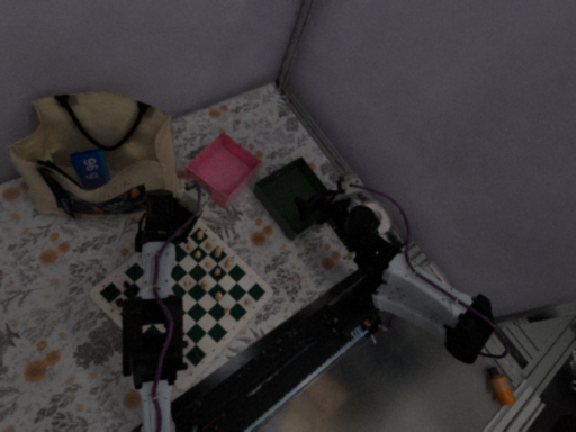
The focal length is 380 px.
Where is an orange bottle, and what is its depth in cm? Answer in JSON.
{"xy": [503, 385], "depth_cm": 108.5}
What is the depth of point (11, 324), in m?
0.88
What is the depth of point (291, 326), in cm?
105.9
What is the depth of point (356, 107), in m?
1.23
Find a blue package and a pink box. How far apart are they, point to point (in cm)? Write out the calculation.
Blue package: pixel (90, 165), depth: about 96.9 cm
Pink box: pixel (233, 167), depth: about 119.4 cm
Offset across the image: about 32.9 cm
Depth offset = 119.4 - 96.9 = 22.5 cm
Distance = sqrt(offset across the image^2 + depth offset^2) = sqrt(32.9^2 + 22.5^2) = 39.9 cm
